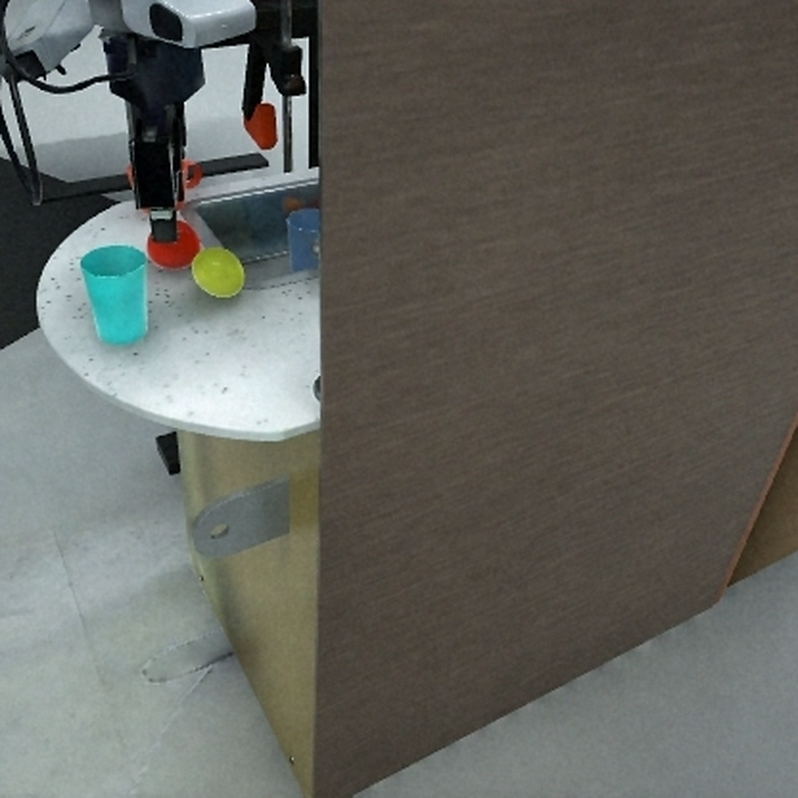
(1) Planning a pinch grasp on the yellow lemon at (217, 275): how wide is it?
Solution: around 44mm
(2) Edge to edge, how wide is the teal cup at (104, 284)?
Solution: around 42mm
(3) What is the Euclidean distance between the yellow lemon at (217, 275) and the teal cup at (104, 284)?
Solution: around 103mm
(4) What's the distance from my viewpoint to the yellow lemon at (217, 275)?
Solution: around 724mm
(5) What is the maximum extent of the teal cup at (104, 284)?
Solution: around 78mm
